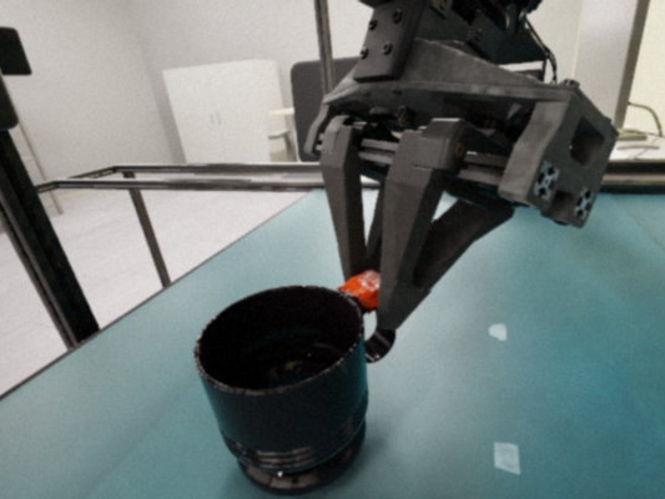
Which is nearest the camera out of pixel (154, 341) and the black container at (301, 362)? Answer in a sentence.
The black container at (301, 362) is in front.
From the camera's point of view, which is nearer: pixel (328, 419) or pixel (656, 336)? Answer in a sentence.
That would be pixel (328, 419).
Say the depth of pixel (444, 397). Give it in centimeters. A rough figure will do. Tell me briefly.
Somewhere near 21 centimeters.
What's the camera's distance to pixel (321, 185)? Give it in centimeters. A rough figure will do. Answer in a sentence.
Pixel (321, 185) sits about 64 centimeters away.
